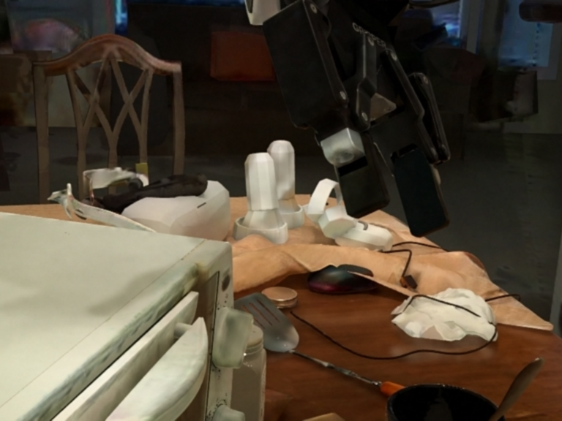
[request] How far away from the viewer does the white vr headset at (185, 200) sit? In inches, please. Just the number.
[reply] 45.5
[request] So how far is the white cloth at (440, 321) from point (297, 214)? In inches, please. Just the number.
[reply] 16.1
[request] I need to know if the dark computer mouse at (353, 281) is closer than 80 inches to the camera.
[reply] yep
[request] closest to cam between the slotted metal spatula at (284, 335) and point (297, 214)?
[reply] slotted metal spatula at (284, 335)
